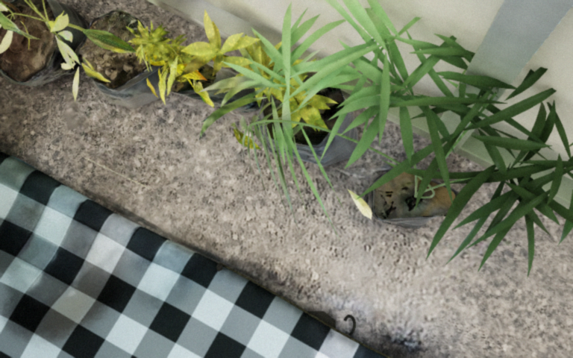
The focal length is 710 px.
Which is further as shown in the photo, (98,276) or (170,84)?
(98,276)

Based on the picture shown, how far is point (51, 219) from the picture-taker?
116.0 cm

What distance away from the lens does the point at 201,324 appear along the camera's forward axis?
1.11 m

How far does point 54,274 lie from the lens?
114.7cm

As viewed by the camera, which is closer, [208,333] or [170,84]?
[170,84]

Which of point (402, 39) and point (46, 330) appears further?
point (46, 330)

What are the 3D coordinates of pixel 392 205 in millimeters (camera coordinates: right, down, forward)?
(162, 40, 1082)

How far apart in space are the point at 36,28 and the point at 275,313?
0.60m

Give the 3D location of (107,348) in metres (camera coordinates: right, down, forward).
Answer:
(-0.283, 0.268, 1.120)

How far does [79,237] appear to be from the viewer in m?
1.15

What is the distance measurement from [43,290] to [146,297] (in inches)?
6.75

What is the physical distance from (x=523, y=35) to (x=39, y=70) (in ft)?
2.59

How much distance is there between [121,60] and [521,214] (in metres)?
0.67

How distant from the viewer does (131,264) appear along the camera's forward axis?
1137 mm

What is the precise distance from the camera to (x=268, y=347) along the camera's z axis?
3.606 ft

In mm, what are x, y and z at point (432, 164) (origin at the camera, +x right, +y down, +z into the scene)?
(163, -16, 793)

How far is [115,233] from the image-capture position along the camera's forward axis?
1.15m

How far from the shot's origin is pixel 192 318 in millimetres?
1114

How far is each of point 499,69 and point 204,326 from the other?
620mm

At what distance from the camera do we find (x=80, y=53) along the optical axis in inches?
44.68

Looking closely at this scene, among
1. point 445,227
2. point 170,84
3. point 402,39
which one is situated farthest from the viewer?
point 170,84

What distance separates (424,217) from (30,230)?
633 millimetres

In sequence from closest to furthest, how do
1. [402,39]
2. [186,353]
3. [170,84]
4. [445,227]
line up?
[402,39] → [445,227] → [170,84] → [186,353]
